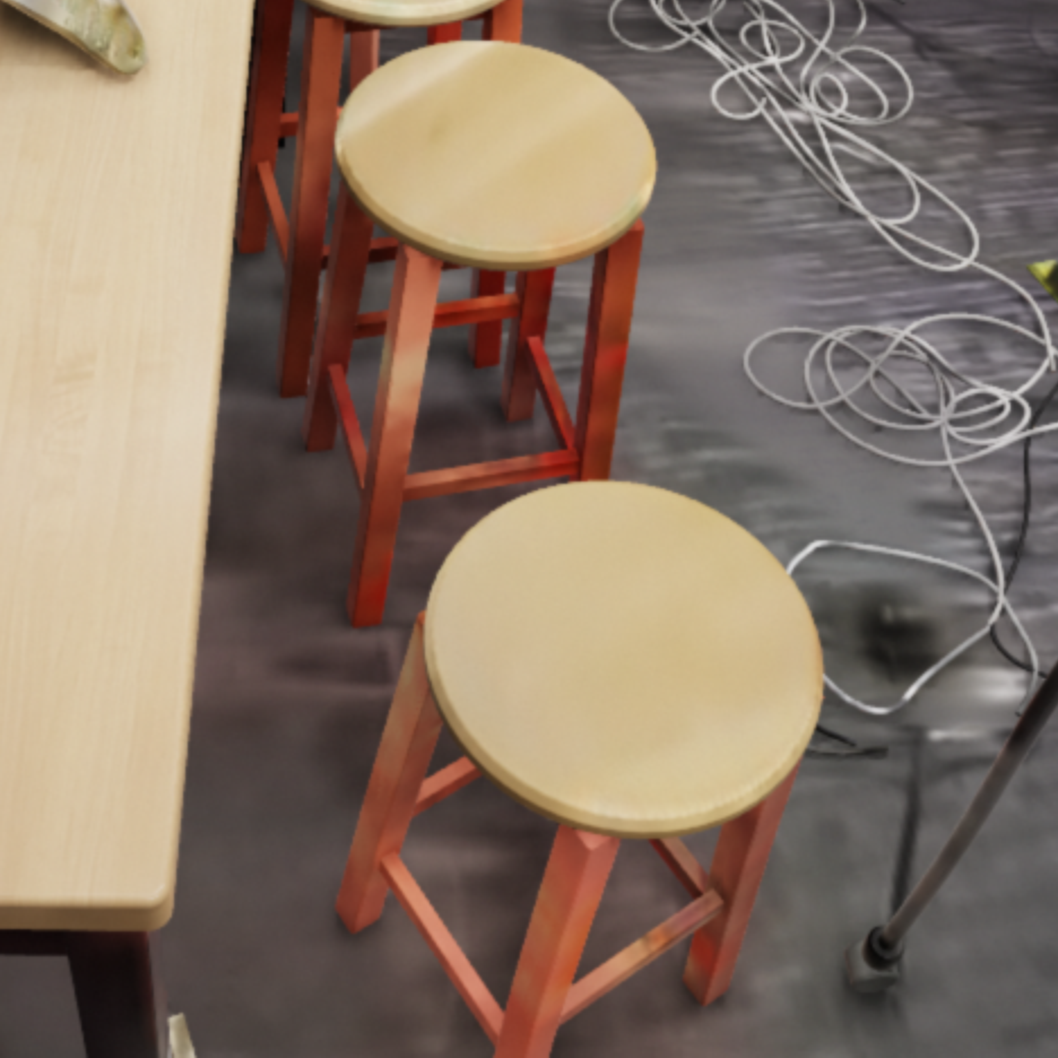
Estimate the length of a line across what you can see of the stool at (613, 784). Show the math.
Physical size ≈ 37.6 cm
Endpoints: (388, 709), (774, 838)
Apparent size = √((774 − 388)² + (838 − 709)²) = 407 px
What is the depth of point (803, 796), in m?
2.074
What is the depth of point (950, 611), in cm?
227.0
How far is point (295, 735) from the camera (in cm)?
205.9
